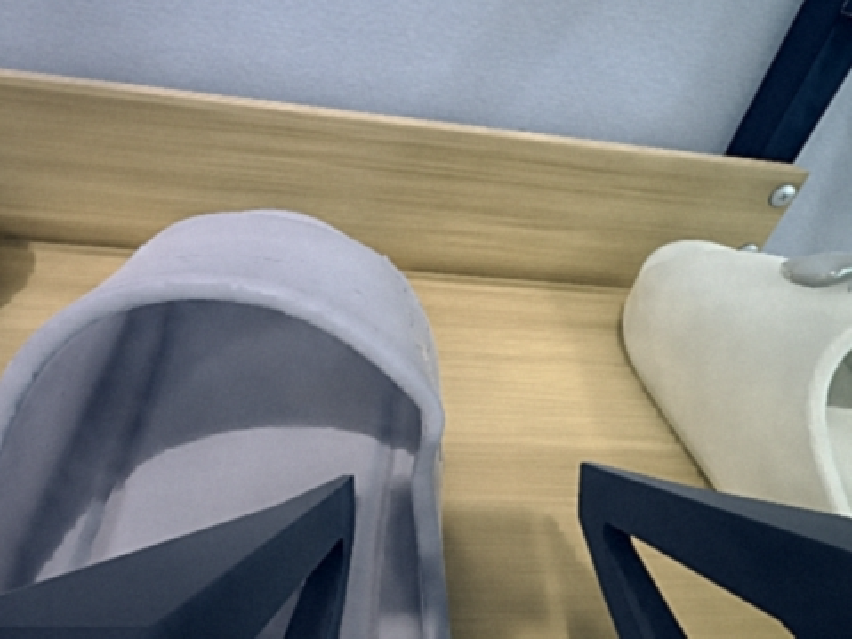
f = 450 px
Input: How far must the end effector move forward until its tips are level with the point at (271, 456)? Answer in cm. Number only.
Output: 1.8
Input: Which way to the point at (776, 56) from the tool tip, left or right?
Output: right
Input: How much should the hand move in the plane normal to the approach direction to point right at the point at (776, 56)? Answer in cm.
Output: right: 17.1 / up: 15.3
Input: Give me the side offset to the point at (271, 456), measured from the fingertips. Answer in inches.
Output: left: 2.1
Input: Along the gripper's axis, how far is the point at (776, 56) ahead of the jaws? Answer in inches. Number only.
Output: 5.6
